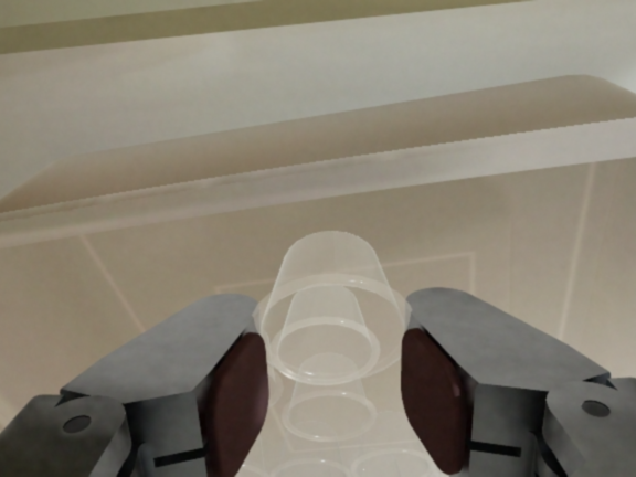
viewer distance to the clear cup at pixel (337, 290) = 18 cm
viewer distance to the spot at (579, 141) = 11 cm
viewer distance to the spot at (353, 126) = 16 cm
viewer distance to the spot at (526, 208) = 21 cm
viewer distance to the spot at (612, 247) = 21 cm
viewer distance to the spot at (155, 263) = 23 cm
